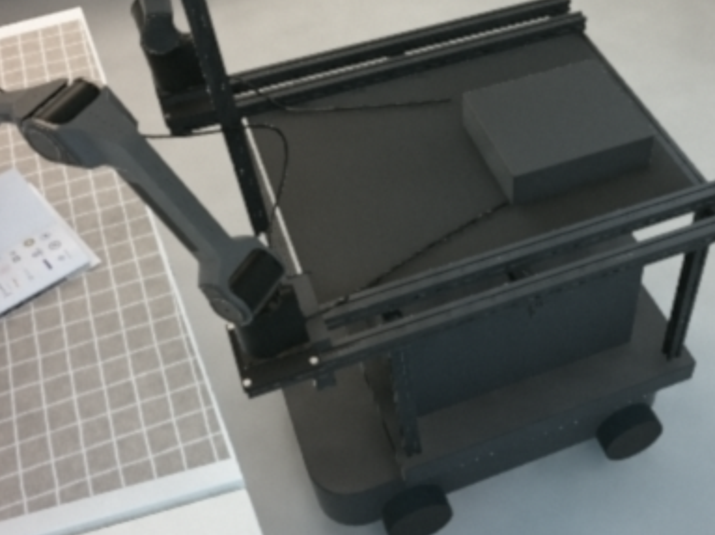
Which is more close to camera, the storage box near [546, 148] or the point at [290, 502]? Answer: the storage box near [546, 148]
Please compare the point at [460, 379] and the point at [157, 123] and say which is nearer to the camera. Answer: the point at [460, 379]
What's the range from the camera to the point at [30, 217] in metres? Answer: 1.49 metres
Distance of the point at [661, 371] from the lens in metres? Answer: 1.76 metres
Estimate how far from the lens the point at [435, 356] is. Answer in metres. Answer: 1.63 metres
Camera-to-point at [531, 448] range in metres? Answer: 1.84 metres
